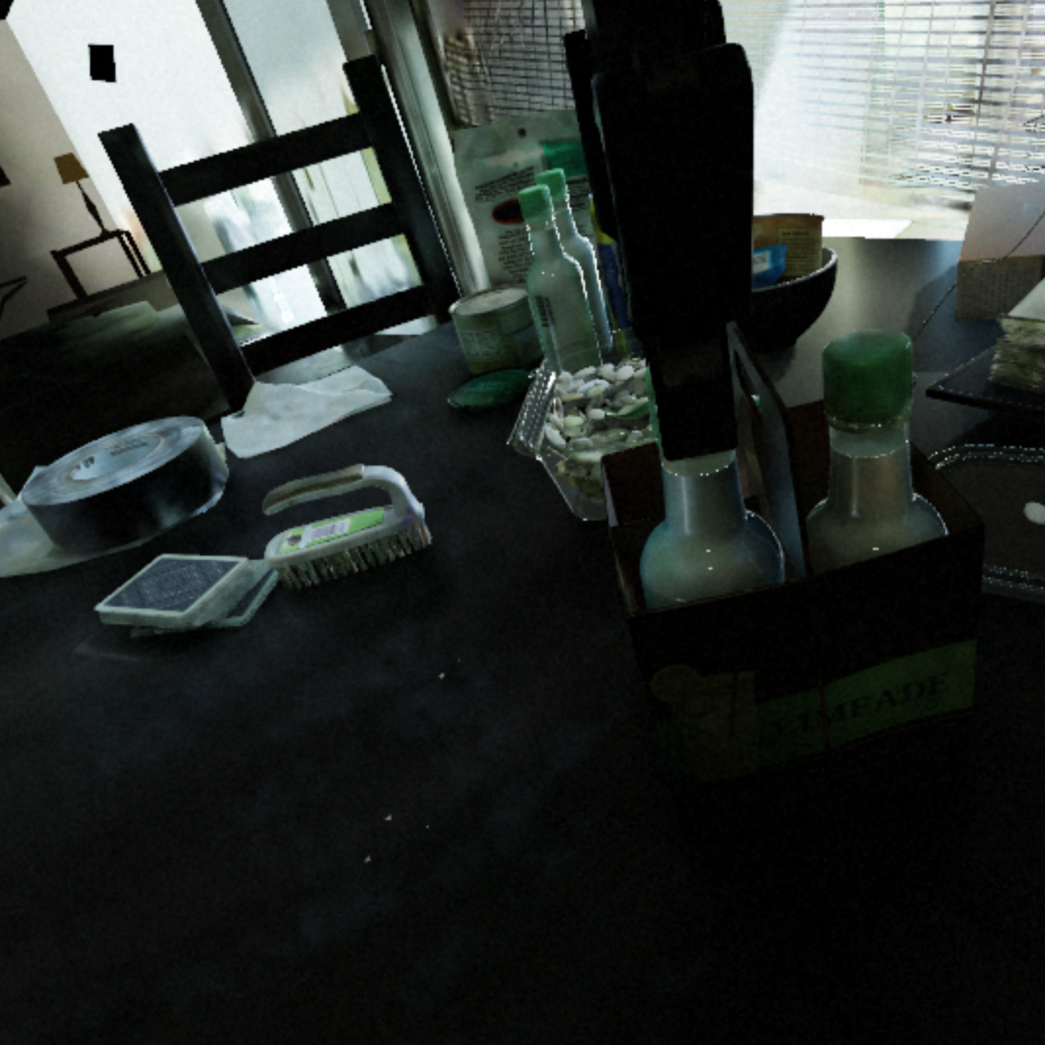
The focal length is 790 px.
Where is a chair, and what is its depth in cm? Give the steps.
Location: (141, 173)
Opposite edges: (164, 273), (414, 167)
Size in the image = √((414 - 164)² + (273 - 167)²) = 272 px
True size ≈ 40.6 cm
Depth = focal length · true size / size in the image = 790 · 40.6 / 272 = 117.9 cm
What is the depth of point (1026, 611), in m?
0.359
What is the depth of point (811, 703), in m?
0.264
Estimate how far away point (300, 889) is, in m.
0.324
